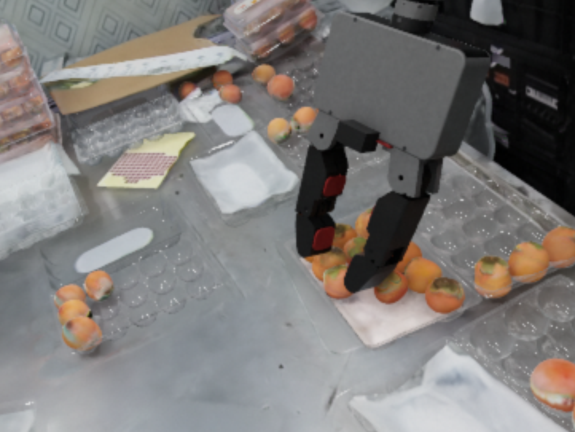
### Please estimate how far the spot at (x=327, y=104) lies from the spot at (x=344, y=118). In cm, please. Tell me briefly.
roughly 3.1 cm

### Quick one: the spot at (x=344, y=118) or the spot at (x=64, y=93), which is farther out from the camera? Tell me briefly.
The spot at (x=64, y=93), I'd say.

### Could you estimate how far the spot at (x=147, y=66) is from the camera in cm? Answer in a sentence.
It's roughly 145.3 cm from the lens.

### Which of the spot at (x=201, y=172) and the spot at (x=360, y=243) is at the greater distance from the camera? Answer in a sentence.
The spot at (x=201, y=172) is the more distant one.

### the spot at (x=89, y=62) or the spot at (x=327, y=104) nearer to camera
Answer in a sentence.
The spot at (x=327, y=104) is closest.

